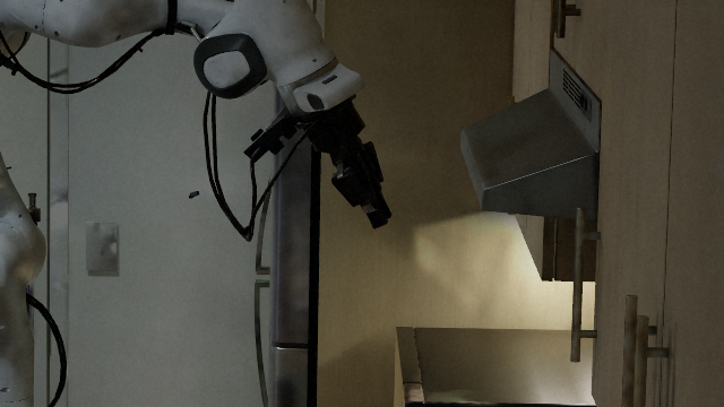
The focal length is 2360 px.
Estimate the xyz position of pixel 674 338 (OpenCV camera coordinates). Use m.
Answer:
(0.305, 0.132, 2.304)

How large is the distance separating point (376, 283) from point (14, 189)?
4.730ft

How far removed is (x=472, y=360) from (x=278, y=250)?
0.55m

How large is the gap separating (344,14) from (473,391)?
87.4 centimetres

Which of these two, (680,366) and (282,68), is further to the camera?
(282,68)

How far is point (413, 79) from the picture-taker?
459.3 centimetres

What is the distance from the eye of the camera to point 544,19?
3.88 metres

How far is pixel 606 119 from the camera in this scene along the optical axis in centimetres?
295.4

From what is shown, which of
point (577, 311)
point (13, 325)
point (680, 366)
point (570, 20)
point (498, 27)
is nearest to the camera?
point (680, 366)

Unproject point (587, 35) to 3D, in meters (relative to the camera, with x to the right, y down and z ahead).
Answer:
(0.309, -0.230, 3.230)

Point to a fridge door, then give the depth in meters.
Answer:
[285, 366], 4.726 meters

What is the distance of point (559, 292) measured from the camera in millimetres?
4661

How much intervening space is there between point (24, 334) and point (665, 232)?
1.21 metres

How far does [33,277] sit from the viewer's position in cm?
334.7

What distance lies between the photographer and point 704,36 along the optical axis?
2153 mm

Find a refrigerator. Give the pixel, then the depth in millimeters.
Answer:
(287, 328), 4713 millimeters

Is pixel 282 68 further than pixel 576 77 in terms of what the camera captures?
No

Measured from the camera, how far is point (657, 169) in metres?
2.45

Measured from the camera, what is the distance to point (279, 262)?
469.4 cm
